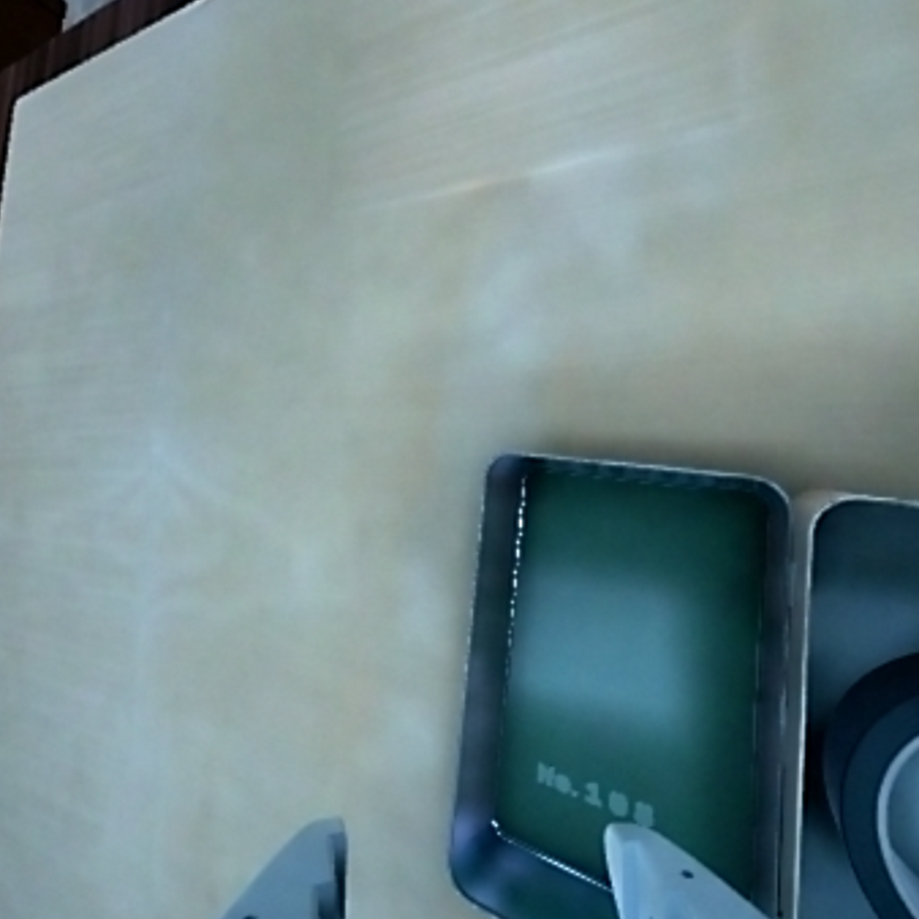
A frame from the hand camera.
The side offset from the fingertips to the spot at pixel (x=156, y=520) works out to 5.8 in left.
The lateral correction needed for the spot at pixel (x=227, y=314) is to the left.
Measured from the fingertips, the spot at pixel (x=482, y=314) is 5.5 in away.
The axial distance from the jaws to the spot at pixel (x=156, y=520) is 6.1 in.
For the fingertips to be even with the spot at pixel (x=227, y=314), the arm must advance 5.5 in.
